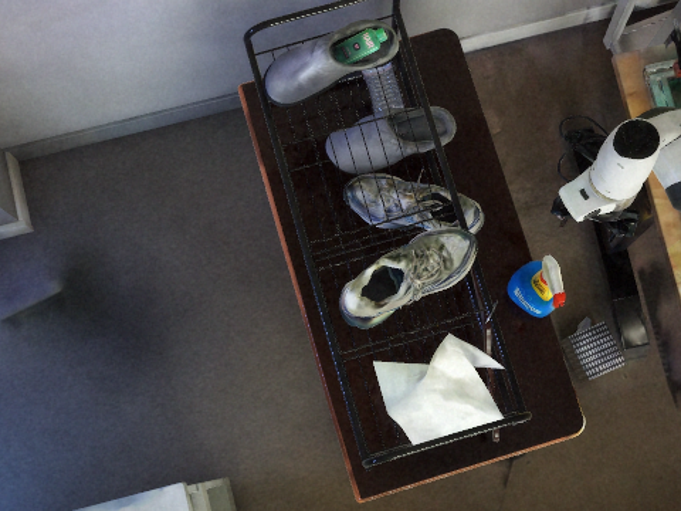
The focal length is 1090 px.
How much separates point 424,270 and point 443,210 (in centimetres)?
26.1

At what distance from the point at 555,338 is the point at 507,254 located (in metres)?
0.200

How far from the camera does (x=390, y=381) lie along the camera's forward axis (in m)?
1.890

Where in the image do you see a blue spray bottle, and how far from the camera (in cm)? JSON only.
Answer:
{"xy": [525, 280], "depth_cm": 212.2}

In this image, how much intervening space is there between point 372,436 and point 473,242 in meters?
0.517

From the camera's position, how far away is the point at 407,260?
1864 mm

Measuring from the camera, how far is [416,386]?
1.860 meters

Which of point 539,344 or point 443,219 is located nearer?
point 443,219

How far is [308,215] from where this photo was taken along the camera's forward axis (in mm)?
2297

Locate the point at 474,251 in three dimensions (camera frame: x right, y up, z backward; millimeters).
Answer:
(239, 6, -1932)

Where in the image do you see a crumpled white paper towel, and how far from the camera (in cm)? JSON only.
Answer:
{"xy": [420, 400], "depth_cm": 186.3}

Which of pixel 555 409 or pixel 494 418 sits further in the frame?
pixel 555 409

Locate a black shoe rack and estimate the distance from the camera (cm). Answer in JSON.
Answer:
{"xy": [336, 356], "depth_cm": 192.1}

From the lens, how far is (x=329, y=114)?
7.666 feet

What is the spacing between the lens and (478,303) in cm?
205.9

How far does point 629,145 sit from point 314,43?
0.617m

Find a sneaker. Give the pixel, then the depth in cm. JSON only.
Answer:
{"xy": [396, 278], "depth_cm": 188.6}

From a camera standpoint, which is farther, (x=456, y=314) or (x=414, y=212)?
(x=456, y=314)

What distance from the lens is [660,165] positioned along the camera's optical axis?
1.722 m

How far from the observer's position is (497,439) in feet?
6.835

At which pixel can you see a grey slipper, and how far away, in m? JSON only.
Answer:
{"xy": [301, 74], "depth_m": 1.950}

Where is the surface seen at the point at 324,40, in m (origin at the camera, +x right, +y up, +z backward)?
(-0.029, 0.387, -1.961)
